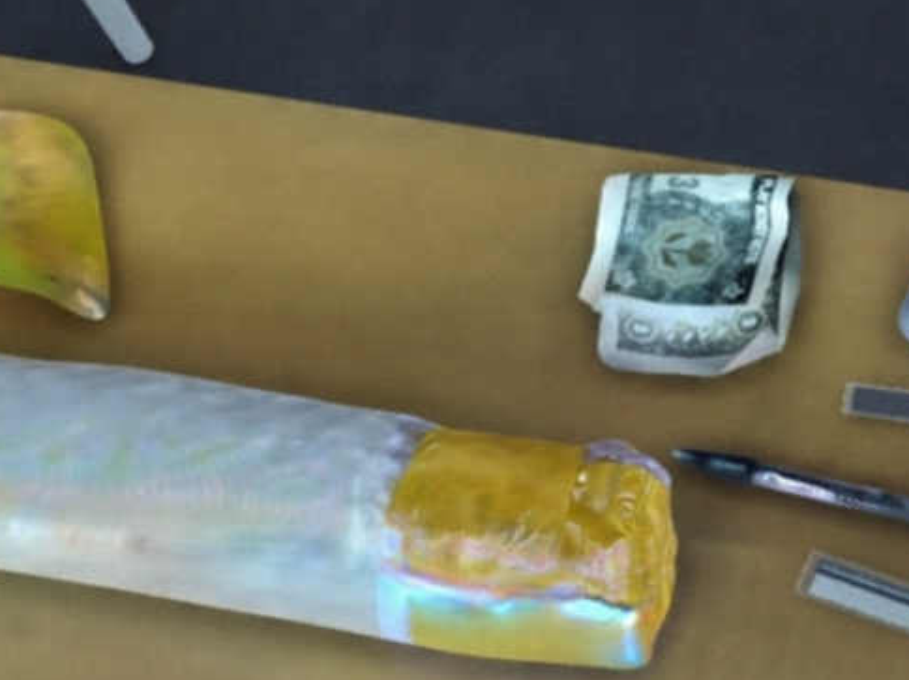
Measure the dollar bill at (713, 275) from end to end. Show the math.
Actual size ≈ 7.6 cm
Edge pixels: (586, 275), (799, 275)
Apparent size = 799 − 586 = 213 px
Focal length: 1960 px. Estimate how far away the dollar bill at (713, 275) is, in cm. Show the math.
Depth = focal length × actual size / apparent size = 1960 × 7.6 / 213 = 69.9 cm
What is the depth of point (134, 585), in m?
0.652
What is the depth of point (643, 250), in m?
0.727
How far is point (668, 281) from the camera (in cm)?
71.7
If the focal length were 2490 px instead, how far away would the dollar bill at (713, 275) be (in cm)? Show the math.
Depth = focal length × actual size / apparent size = 2490 × 7.6 / 213 = 88.8 cm
